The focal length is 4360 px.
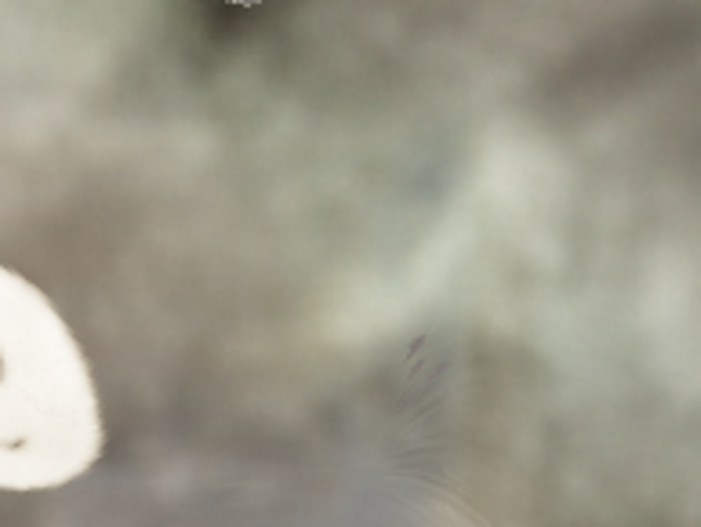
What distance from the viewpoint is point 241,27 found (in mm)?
532

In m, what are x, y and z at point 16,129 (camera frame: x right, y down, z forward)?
(-0.040, -0.016, 0.522)

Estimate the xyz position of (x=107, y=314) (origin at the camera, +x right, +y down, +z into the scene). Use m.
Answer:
(-0.029, 0.006, 0.512)

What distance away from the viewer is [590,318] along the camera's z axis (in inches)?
20.23

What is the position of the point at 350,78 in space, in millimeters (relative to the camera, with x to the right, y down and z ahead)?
(0, -23, 533)

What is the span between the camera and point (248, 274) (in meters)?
0.515

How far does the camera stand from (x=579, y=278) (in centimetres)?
51.9

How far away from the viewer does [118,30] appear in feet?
1.736

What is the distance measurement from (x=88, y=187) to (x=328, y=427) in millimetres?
47

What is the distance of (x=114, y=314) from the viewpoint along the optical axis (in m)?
0.512

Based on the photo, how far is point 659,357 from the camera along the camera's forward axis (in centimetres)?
51.2

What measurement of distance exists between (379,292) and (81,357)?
0.117ft

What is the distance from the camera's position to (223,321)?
1.677ft

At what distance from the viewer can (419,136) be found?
529mm

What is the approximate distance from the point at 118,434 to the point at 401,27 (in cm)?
6.9

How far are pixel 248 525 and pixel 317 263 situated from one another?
1.85 inches
